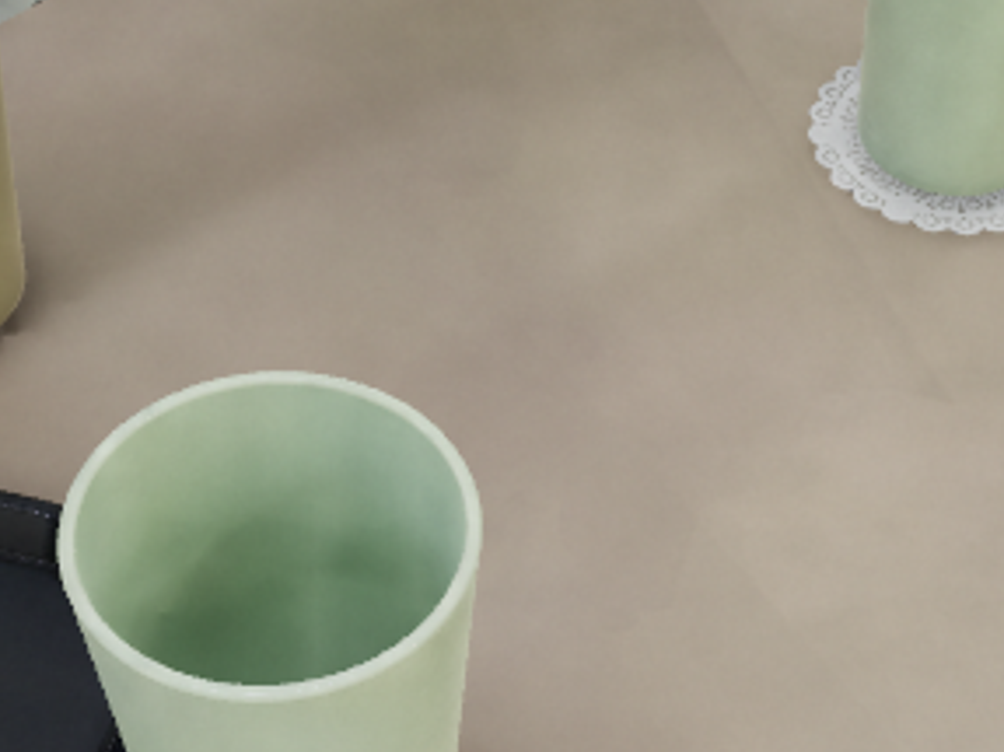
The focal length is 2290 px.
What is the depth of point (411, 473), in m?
0.514
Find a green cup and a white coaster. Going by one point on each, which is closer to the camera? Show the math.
Green cup: at (299, 529), depth: about 54.3 cm
White coaster: at (890, 197), depth: about 79.0 cm
Compare the depths: 54.3 < 79.0
Closer: green cup
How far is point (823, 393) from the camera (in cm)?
73.5
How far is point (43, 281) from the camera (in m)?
0.743
